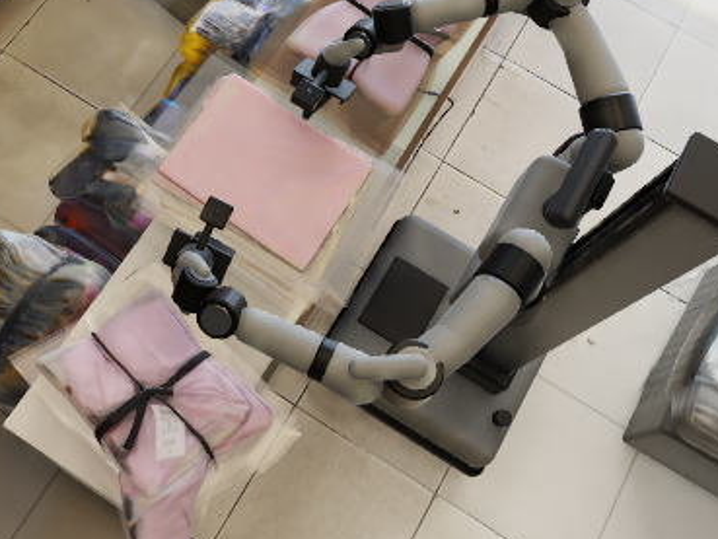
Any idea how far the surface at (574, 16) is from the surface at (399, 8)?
0.29 m
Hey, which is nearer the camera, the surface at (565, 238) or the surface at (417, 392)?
The surface at (417, 392)
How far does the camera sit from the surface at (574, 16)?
1.50 m
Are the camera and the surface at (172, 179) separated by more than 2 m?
Nope
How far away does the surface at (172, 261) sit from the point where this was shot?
1.38 m
